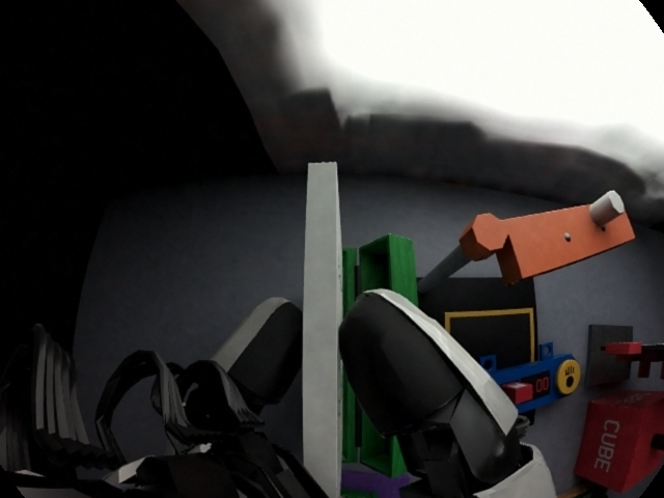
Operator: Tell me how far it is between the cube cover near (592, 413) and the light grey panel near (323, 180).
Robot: The distance is about 40.9 centimeters.
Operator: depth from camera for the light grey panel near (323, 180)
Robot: About 7.2 centimeters from the camera.
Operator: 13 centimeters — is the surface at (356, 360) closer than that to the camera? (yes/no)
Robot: yes
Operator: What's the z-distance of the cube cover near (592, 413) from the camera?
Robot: 18.0 centimeters or so.
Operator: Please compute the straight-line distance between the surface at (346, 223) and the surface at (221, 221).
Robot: 14.7 centimeters or so.
